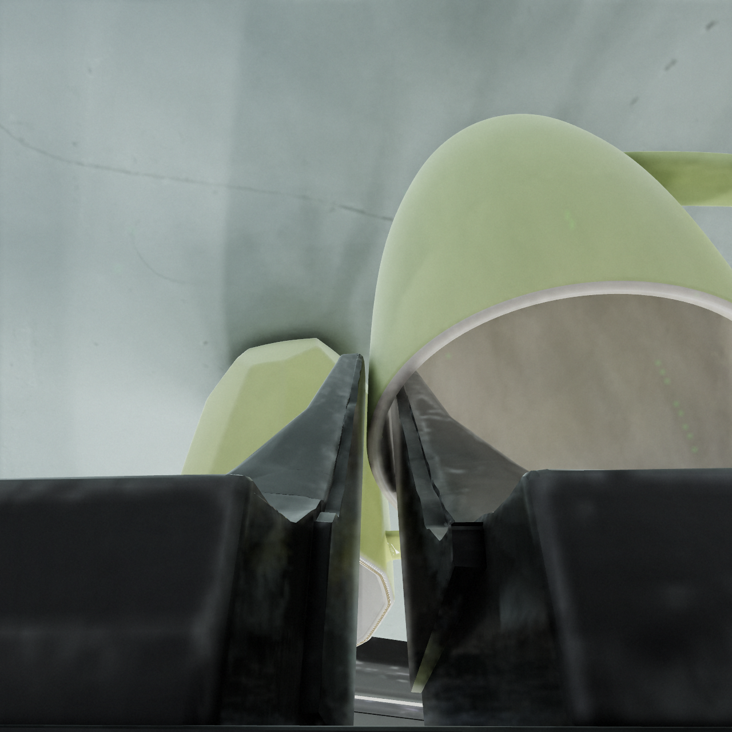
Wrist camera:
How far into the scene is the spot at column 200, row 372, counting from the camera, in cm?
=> About 30.6 centimetres from the camera.
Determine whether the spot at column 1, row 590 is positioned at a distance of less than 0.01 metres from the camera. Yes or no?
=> No
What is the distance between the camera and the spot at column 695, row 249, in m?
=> Roughly 0.116 metres.
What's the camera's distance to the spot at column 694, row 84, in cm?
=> 22.3 centimetres, roughly.
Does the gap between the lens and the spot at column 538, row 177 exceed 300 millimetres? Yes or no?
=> No
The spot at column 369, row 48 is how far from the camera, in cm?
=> About 21.7 centimetres from the camera.
